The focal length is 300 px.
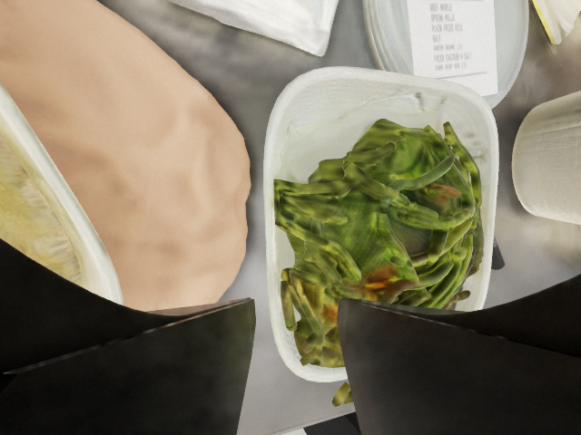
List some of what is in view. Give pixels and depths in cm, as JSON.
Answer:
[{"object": "green bean", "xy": [403, 284], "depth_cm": 13.6}]

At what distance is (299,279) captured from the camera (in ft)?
0.44

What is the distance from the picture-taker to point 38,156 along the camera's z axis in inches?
3.54

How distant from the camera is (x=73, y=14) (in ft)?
0.39

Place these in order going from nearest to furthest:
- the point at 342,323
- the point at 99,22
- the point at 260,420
the point at 342,323
the point at 99,22
the point at 260,420

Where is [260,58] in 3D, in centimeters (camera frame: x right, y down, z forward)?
(-1.7, -8.8, 16.3)

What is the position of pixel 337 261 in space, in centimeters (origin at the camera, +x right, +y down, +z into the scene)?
(2.1, 2.0, 13.4)

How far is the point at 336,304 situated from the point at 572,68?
356 millimetres

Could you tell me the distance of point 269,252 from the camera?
0.397ft

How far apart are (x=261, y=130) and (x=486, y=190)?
0.14 meters

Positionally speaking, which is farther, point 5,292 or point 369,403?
point 369,403

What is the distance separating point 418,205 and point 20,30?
17.7cm

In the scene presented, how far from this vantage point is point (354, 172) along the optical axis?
0.13 m

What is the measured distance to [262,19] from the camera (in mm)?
151

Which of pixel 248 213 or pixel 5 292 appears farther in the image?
pixel 248 213

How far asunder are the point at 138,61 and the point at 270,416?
8.21 inches

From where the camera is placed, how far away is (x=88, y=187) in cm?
12.8

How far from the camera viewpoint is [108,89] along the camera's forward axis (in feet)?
0.42
